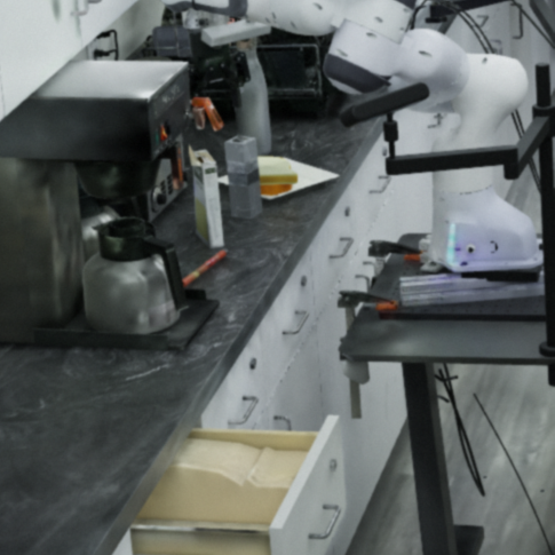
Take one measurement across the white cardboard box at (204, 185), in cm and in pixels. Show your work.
Actual size ≈ 18.7 cm
Opposite edges: (202, 149), (210, 248)
Size in the image = √((210 - 202)² + (248 - 149)²) = 99 px
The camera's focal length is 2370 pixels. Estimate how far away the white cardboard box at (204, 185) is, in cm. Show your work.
Depth = focal length × actual size / size in the image = 2370 × 18.7 / 99 = 447.7 cm
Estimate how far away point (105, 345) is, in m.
3.998
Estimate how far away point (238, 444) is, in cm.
379.3
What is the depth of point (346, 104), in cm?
524.9
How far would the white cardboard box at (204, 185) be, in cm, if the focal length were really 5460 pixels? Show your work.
Depth = focal length × actual size / size in the image = 5460 × 18.7 / 99 = 1031.3 cm
